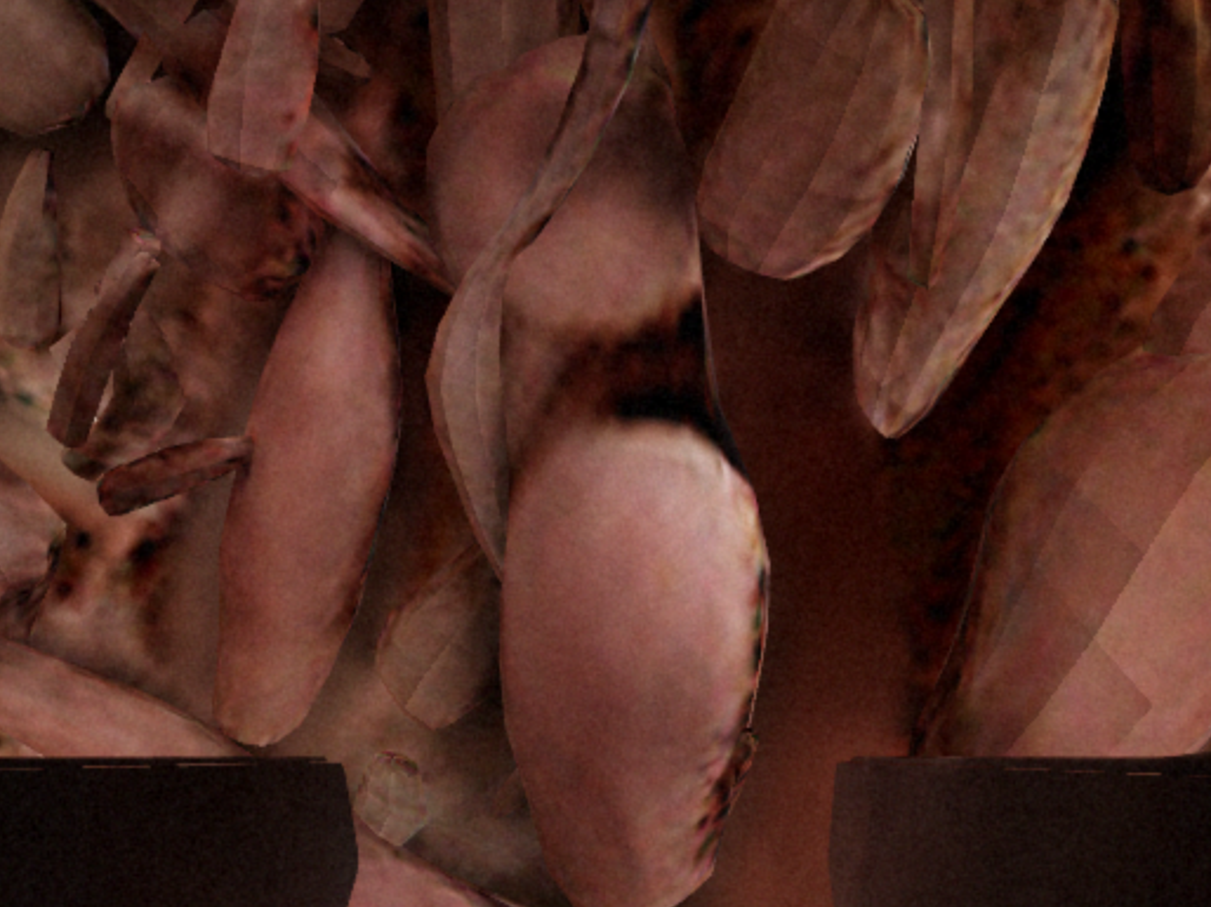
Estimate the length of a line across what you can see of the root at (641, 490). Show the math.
Physical size ≈ 2.2 cm
Edge pixels: (509, 490), (753, 490)
Size in the image = 753 - 509 = 244 px
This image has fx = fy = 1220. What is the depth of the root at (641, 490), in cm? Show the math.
Depth = focal length * physical size / size in the image = 1220 * 2.2 / 244 = 11.0 cm
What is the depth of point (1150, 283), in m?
0.114
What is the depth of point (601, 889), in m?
0.115
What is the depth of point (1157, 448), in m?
0.097
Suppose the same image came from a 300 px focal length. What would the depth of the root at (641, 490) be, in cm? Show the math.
Depth = focal length * physical size / size in the image = 300 * 2.2 / 244 = 2.7 cm
